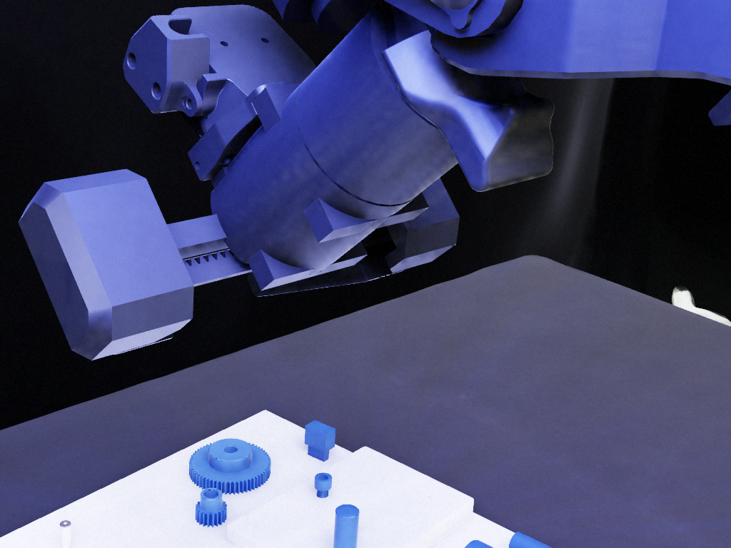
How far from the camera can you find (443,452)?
35.53 inches

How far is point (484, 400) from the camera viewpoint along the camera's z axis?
0.989m

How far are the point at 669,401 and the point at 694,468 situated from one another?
0.379ft

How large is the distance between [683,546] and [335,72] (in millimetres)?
569

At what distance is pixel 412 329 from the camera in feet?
3.685

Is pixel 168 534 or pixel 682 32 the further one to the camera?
pixel 168 534

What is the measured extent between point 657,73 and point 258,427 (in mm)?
675

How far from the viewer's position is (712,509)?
84.6 cm

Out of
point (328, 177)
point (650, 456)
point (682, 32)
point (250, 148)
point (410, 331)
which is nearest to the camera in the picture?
point (682, 32)

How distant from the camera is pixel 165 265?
385 millimetres

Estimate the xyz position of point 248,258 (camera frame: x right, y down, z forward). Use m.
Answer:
(-0.044, -0.006, 0.413)

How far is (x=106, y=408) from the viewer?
937mm

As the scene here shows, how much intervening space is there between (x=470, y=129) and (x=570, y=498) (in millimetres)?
575

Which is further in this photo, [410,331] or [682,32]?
[410,331]

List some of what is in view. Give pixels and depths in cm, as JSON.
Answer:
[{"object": "blue peg", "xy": [350, 539], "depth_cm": 72.0}, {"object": "small blue gear", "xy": [210, 499], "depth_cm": 77.3}]

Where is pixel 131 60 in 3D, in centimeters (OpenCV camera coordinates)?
(-8.8, -8.0, 41.2)

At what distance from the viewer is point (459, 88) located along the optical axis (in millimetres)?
334

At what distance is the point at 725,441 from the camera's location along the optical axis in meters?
0.945
